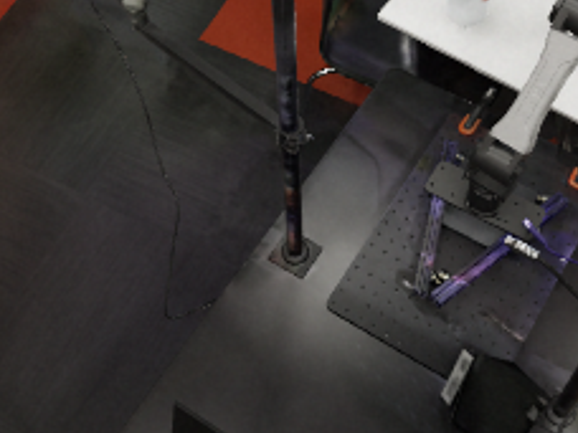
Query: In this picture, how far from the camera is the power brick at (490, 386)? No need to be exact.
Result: The depth is 1.6 metres.
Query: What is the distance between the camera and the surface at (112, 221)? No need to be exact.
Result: About 2.7 metres from the camera.
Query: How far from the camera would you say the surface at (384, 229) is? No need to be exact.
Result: Maybe 1.7 metres.
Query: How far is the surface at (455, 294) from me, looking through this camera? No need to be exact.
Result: Maybe 1.7 metres.
